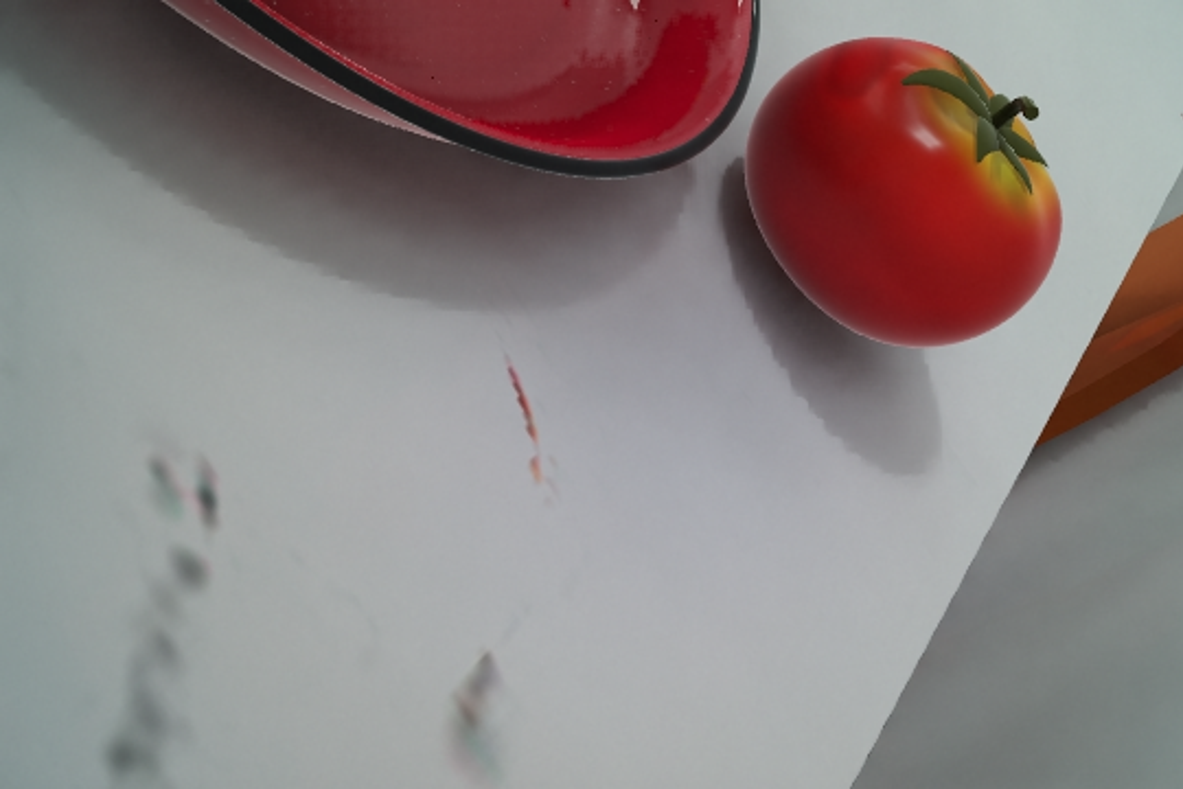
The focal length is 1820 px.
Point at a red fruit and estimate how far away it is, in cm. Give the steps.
Pixel: (969, 207)
Opposite edges: (864, 37), (939, 346)
Size in the image = sqrt((939 - 864)**2 + (346 - 37)**2) = 318 px
Actual size ~ 6.9 cm
Distance from the camera = focal length * actual size / size in the image = 1820 * 6.9 / 318 = 39.5 cm
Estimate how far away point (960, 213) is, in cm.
37.7
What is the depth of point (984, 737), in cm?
101.6
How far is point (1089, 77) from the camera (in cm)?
70.6
